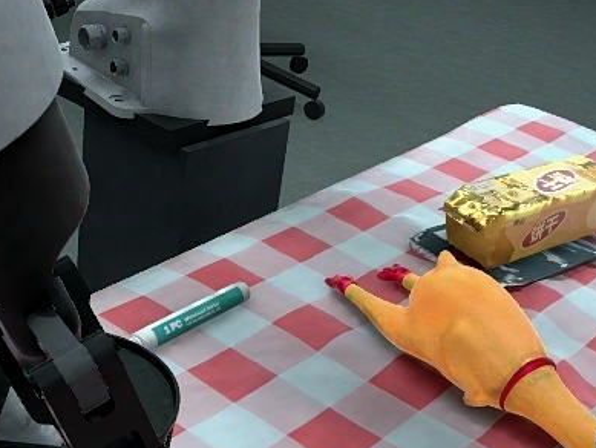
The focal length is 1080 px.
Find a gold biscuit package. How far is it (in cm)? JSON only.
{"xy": [558, 217], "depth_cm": 86.0}
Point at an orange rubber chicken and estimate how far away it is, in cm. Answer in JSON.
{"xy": [497, 330], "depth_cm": 66.9}
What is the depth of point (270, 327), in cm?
72.6
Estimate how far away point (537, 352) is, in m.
0.669
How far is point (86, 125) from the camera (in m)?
1.041
